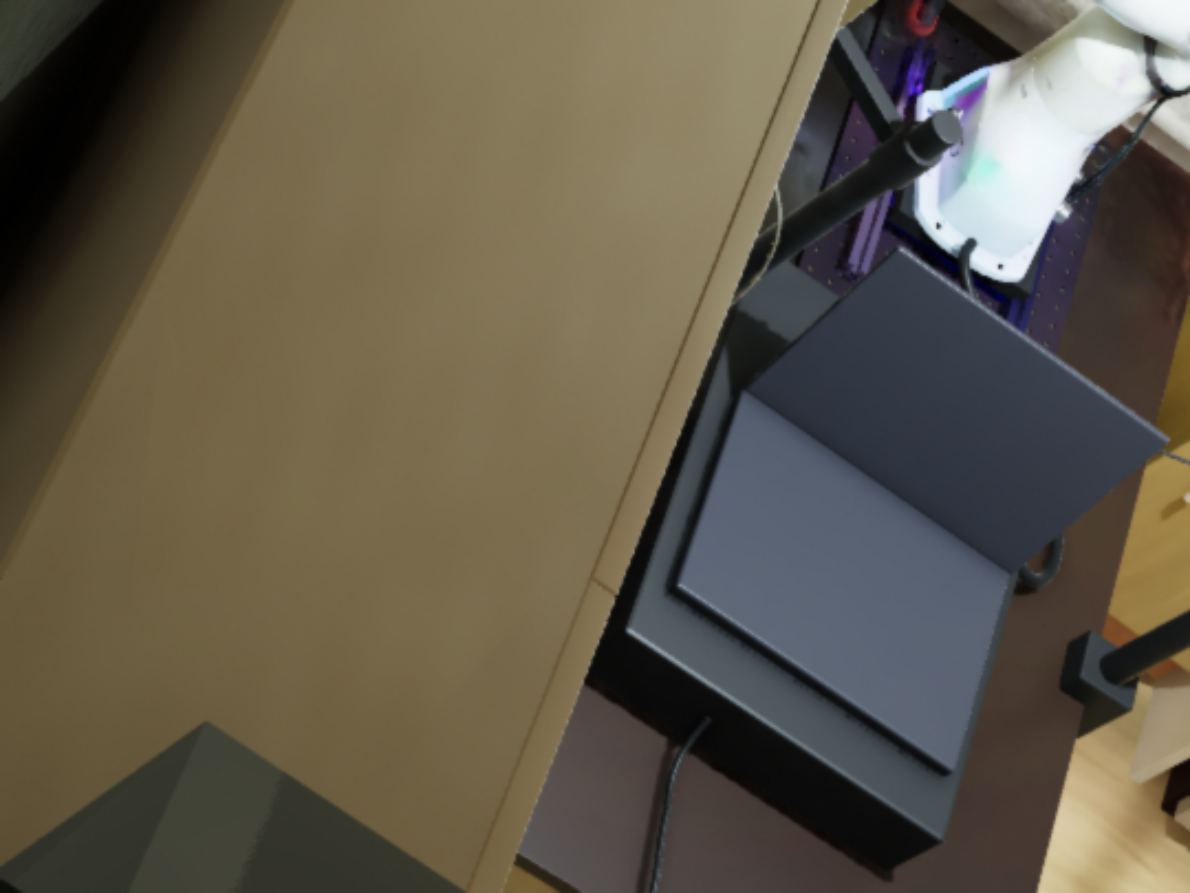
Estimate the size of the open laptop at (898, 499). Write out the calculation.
Real size ≈ 37.8 cm
Opposite edges: (784, 671), (1014, 326)
Apparent size = √((1014 - 784)² + (671 - 326)²) = 415 px
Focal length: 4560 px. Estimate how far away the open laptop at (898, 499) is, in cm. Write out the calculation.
Distance from the camera = focal length · real size / apparent size = 4560 · 37.8 / 415 = 415.3 cm
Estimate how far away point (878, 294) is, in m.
4.15
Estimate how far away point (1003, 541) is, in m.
4.32
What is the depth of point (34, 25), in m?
3.27
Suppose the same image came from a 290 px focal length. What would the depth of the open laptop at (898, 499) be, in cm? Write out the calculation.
Distance from the camera = focal length · real size / apparent size = 290 · 37.8 / 415 = 26.4 cm
